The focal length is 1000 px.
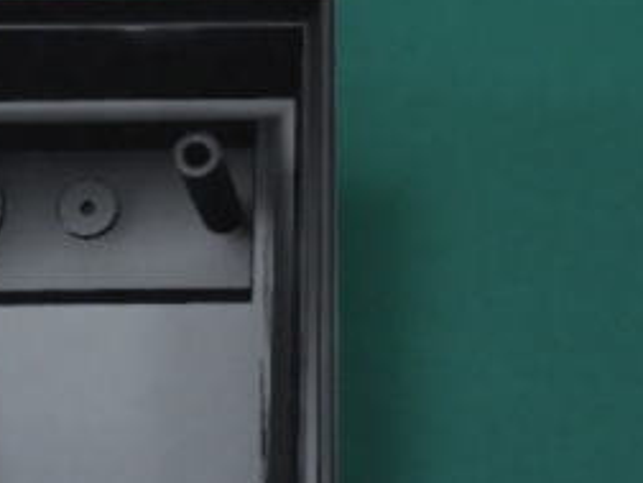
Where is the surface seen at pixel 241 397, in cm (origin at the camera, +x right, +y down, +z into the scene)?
(-1.2, 2.3, 14.6)

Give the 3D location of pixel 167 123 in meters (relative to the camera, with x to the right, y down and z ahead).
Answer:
(-0.024, -0.019, 0.161)

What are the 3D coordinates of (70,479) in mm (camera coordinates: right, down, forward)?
(-36, 34, 144)

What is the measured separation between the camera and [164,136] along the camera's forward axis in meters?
0.166

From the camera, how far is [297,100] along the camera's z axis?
15.8cm

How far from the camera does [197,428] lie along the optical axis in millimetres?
145

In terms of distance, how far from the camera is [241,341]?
0.148m

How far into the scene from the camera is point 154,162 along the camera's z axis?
0.553ft

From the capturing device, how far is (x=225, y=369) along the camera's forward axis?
0.147m

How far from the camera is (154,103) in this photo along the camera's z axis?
0.160 m

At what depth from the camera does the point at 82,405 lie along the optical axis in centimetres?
14.7

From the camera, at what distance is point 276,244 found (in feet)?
0.499

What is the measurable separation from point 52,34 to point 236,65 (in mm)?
27
